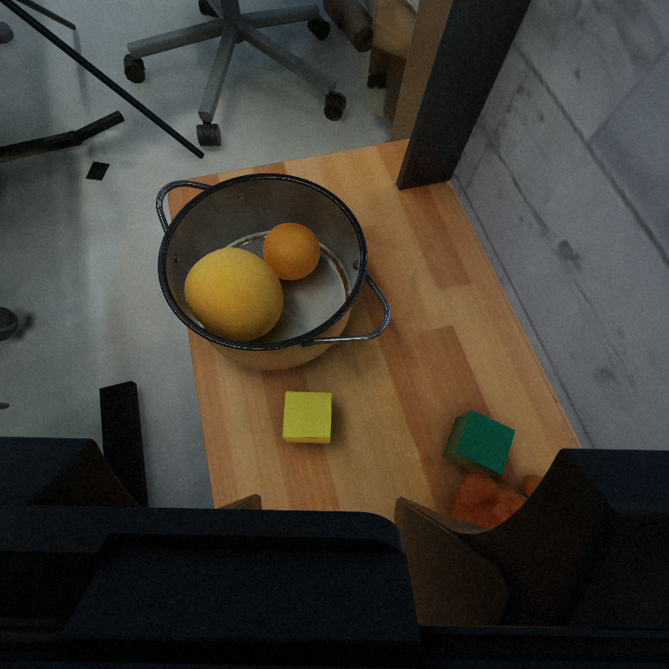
range to the orange at (293, 262): 27 centimetres
pixel (504, 535) depth: 7 centimetres
which farther the green block at (471, 438) vs pixel (665, 142): the green block at (471, 438)
camera range to the yellow ball at (222, 299): 23 centimetres
